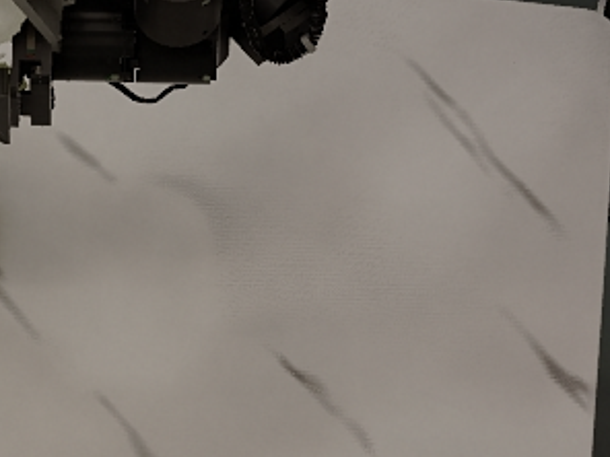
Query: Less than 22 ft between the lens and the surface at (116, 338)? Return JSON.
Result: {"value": true}
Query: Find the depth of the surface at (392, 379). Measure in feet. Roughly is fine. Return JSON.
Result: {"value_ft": 11}
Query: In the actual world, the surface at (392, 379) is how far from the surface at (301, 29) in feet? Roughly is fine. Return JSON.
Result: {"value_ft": 1}
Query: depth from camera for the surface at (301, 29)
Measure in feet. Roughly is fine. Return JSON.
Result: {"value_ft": 10}
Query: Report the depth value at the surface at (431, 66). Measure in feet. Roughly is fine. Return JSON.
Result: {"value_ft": 11}
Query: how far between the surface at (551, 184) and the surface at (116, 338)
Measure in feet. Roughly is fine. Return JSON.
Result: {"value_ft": 1}
